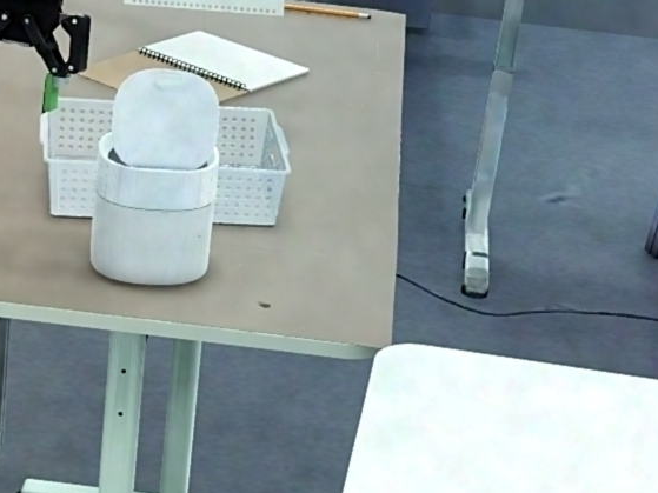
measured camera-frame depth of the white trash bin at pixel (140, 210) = 229 cm
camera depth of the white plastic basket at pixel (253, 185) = 249 cm
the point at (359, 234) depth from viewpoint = 253 cm
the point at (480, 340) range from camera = 438 cm
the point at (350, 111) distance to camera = 291 cm
